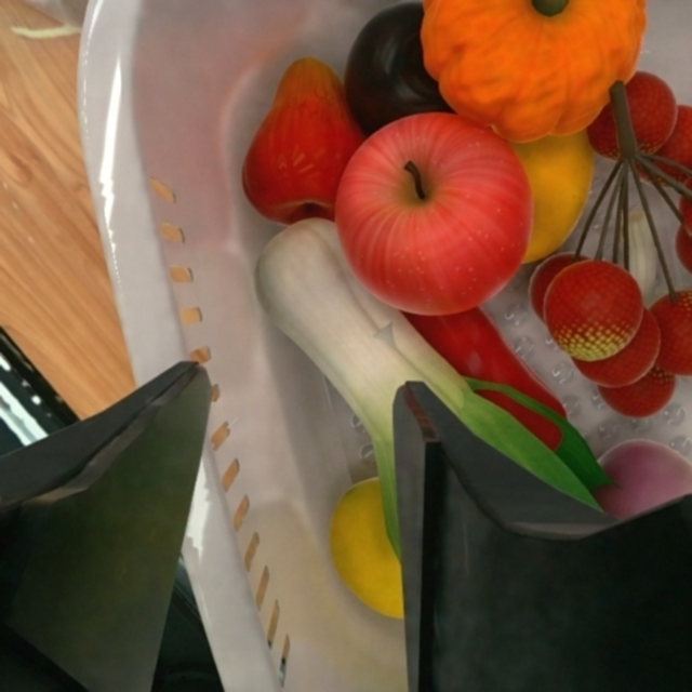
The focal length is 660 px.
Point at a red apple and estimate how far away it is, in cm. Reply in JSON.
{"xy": [438, 196], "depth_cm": 23.6}
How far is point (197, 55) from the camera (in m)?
0.233
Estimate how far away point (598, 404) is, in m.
0.352
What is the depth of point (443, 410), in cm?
12.3
